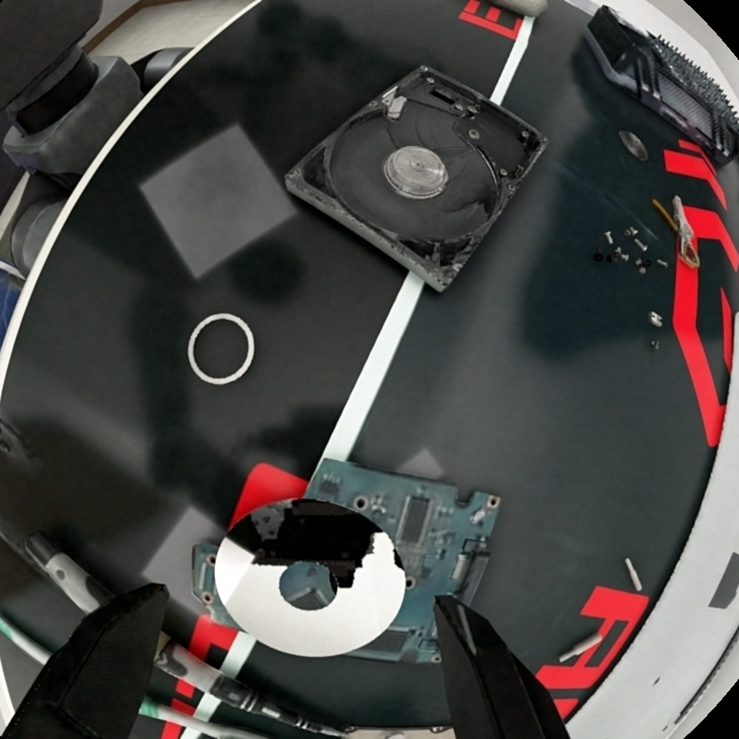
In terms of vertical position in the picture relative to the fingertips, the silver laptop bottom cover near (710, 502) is further up.
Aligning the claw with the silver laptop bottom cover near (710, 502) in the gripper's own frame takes 8.4 inches to the right and 0.4 inches down.
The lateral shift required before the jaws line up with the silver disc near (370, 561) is 0.9 inches to the right.
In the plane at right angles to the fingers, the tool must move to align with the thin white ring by 0.7 inches to the left and 2.4 inches up.
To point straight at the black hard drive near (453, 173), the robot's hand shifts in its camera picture up.
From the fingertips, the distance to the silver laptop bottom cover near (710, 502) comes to 8.5 inches.
